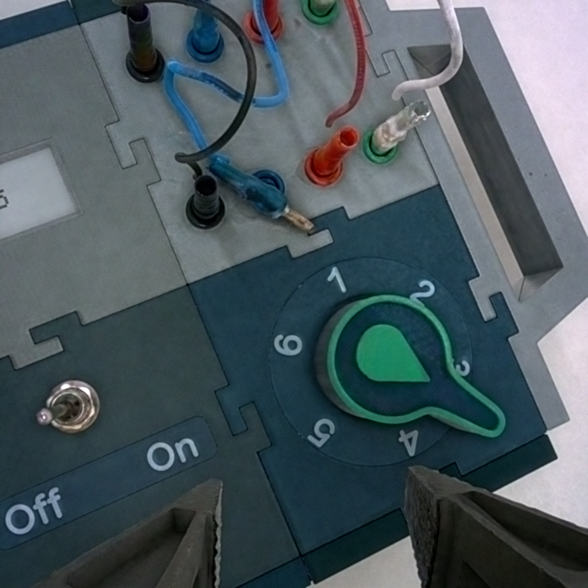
<question>how much further back is the blue cable near (192, 125) compared to the white cable near (456, 63)
Reply in plain English.</question>
<answer>Measured from the camera, the blue cable near (192, 125) sits behind the white cable near (456, 63) by 28 mm.</answer>
<question>Is it the black cable near (252, 64) or the spot at (463, 521) that's farther from the camera? Reply in plain English.</question>
<answer>Looking at the black cable near (252, 64) and the spot at (463, 521), the one further back is the black cable near (252, 64).</answer>
<question>Using depth, how far is the black cable near (252, 64) from the white cable near (456, 63)? Reply in plain English.</question>
<answer>Measured point to point, the black cable near (252, 64) and the white cable near (456, 63) are 60 mm apart.</answer>
